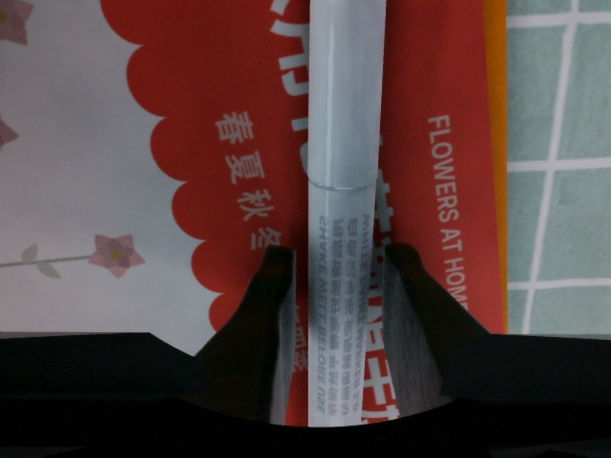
Query: Left or right of the claw is the spot at pixel (530,218)?
a) right
b) left
Result: a)
Query: Hey, is the spot at pixel (550,220) within 200 mm of your fingertips right now?
a) No
b) Yes
Result: b)
Query: How far forward of the tool tip is the spot at pixel (449,81), along the tool axis (mm)?
Result: 11 mm
Query: tcp to the spot at pixel (530,218) along the approach axis, how far
a) 22 mm
b) 58 mm
c) 35 mm
d) 13 mm
Result: c)
Query: For alignment with the spot at pixel (449,81), is a rightward move of the end effector required?
a) Yes
b) No
Result: a)
